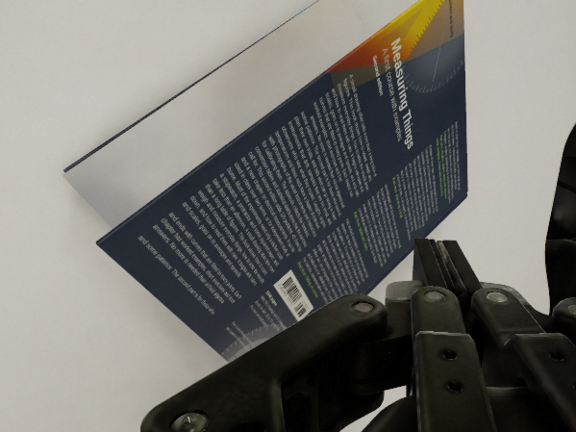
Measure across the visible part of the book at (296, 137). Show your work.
Physical size ≈ 19.9 cm
Endpoints: (240, 52), (388, 275)
Apparent size = √((388 − 240)² + (275 − 52)²) = 268 px
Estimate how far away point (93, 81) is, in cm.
32.9
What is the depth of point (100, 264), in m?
0.34
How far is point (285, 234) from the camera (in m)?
0.28
